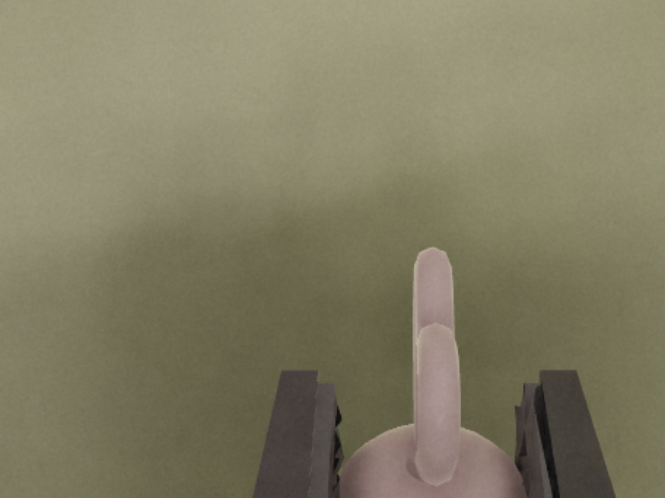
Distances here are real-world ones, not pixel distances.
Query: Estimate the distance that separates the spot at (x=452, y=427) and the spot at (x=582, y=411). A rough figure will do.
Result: 1 inch.
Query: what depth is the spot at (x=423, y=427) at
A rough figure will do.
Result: 5 inches.
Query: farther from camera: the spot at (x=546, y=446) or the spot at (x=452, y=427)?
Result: The spot at (x=546, y=446).
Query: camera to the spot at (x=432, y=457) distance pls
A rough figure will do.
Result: 5 inches.
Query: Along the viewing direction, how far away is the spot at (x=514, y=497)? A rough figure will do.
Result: 5 inches.
